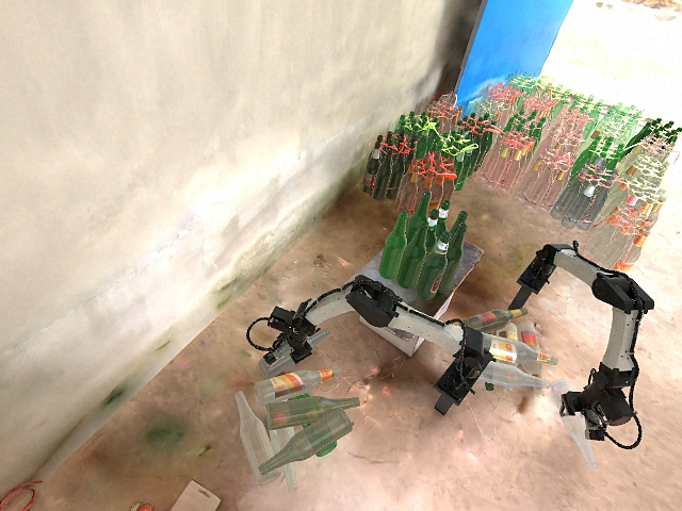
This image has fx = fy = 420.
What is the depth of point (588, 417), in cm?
126.6
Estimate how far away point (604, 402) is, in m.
1.200
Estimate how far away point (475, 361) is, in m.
1.085
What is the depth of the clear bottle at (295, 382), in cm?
131.2
